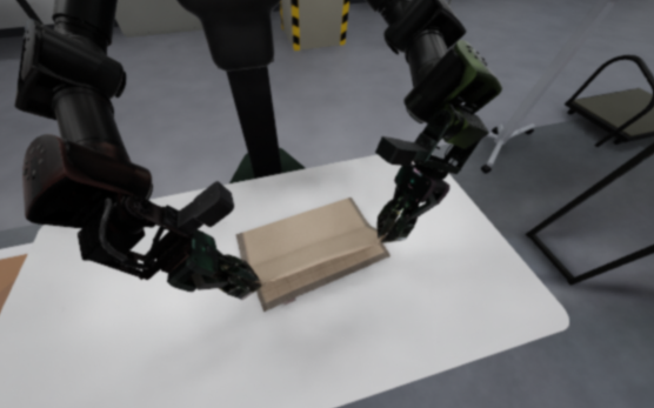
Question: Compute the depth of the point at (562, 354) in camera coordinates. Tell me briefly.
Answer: About 49.5 inches from the camera.

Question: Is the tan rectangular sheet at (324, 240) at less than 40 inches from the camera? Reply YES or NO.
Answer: YES

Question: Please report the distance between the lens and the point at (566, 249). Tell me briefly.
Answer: The camera is 63.5 inches from the point at (566, 249).

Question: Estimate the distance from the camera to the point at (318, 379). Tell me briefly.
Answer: About 18.1 inches from the camera.

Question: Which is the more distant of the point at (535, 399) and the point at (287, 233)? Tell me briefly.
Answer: Probably the point at (535, 399).

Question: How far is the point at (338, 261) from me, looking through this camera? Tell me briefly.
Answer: 23.9 inches from the camera.

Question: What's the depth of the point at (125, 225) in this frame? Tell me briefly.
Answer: Maybe 10.9 inches.

